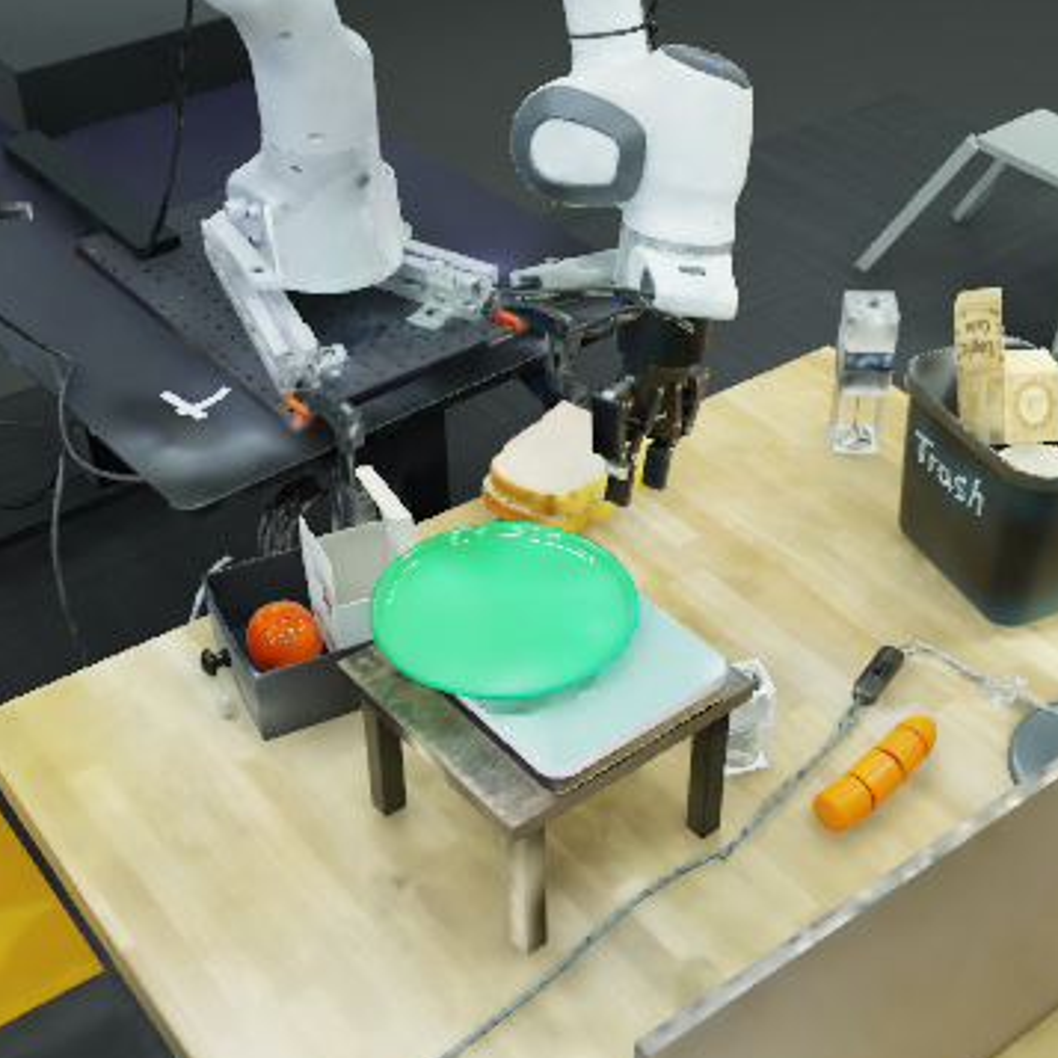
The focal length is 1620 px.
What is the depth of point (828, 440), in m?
1.552
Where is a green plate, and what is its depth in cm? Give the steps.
Location: (475, 620)
Edge pixels: (367, 610), (639, 610)
Span in the image = 639 − 367 = 272 px
Real span ≈ 17.9 cm
Depth = focal length × real span / span in the image = 1620 × 17.9 / 272 = 106.6 cm
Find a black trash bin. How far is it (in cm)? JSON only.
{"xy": [1053, 555], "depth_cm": 129.2}
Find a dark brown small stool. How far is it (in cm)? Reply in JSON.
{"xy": [437, 736], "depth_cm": 103.9}
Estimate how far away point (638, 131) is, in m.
1.200
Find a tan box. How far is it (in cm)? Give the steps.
Location: (994, 410)
Edge pixels: (957, 368), (1054, 363)
Span in the image = √((1054 − 957)² + (368 − 363)²) = 97 px
Real span ≈ 7.8 cm
Depth = focal length × real span / span in the image = 1620 × 7.8 / 97 = 130.3 cm
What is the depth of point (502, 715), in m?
1.017
